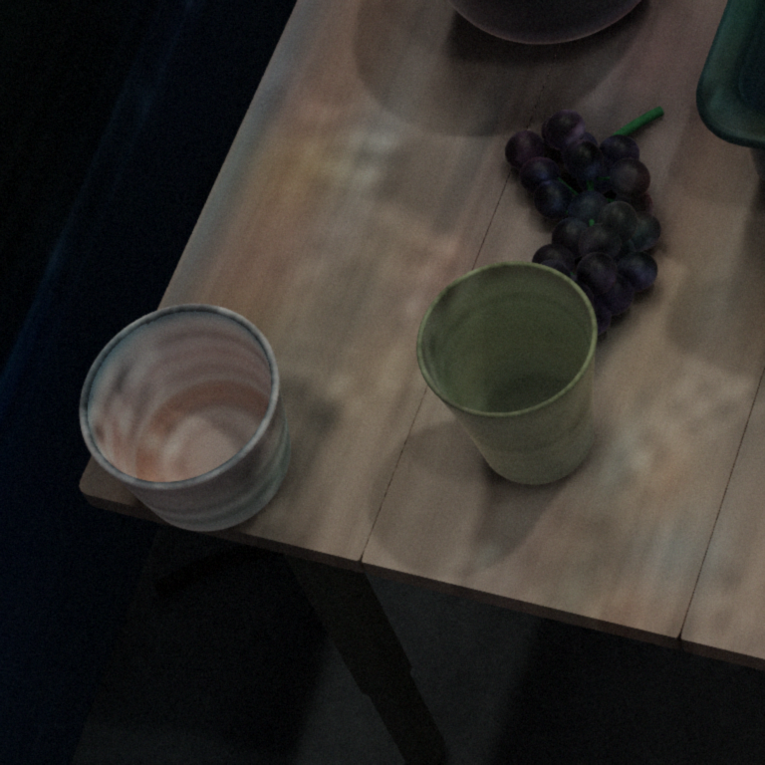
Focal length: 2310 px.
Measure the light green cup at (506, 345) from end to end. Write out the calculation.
Real size ≈ 9.9 cm
Edge pixels: (502, 475), (509, 261)
Size in pixels = √((509 − 502)² + (475 − 261)²) = 214 px
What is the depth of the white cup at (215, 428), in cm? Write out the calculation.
Real size ≈ 10.1 cm
Edge pixels: (111, 338), (280, 484)
Size in pixels = √((280 − 111)² + (484 − 338)²) = 223 px
Depth = focal length × real size / size in pixels = 2310 × 10.1 / 223 = 104.6 cm
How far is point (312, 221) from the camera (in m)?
1.136
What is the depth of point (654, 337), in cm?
106.2
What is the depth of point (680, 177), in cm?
110.3
